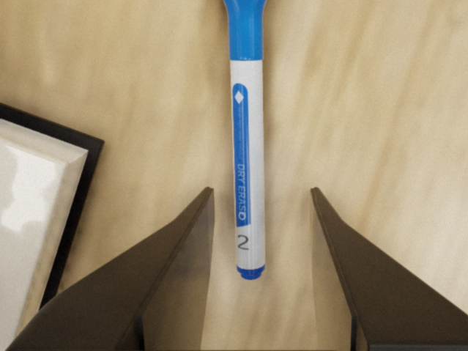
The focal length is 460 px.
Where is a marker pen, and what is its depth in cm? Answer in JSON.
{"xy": [248, 215], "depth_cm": 15.3}
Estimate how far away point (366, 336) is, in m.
0.079
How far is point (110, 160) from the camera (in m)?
0.157
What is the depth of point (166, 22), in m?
0.148
